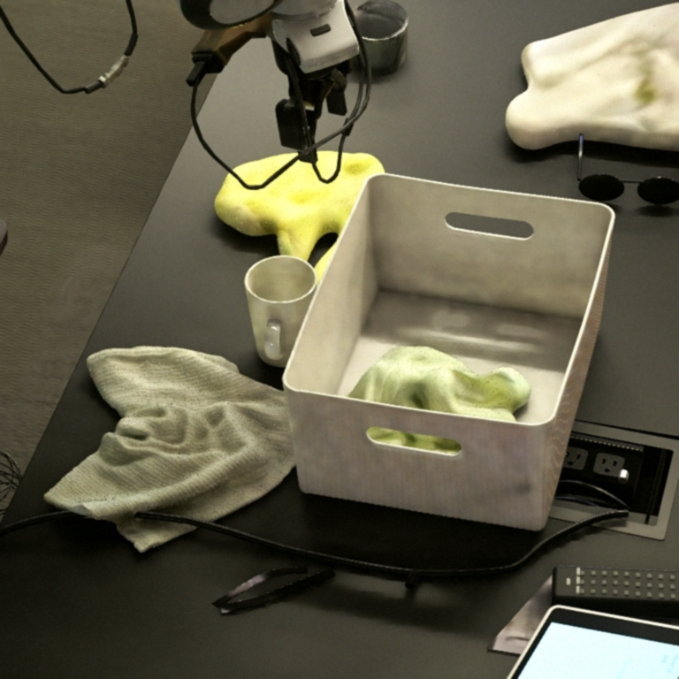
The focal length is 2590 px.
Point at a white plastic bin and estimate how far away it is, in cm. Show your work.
Position in the image: (415, 259)
Edges: (302, 323), (587, 370)
Size in pixels = sqrt((587 - 302)^2 + (370 - 323)^2) = 289 px
Actual size ≈ 31.3 cm
Depth = focal length * actual size / size in pixels = 2590 * 31.3 / 289 = 280.5 cm
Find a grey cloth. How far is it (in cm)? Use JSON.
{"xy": [222, 434], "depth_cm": 283.2}
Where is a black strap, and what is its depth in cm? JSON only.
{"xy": [259, 600], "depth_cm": 267.8}
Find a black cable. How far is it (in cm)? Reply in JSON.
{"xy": [292, 550], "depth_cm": 272.6}
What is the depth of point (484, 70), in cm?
338.6
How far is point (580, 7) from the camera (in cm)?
349.4
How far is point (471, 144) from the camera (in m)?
3.266
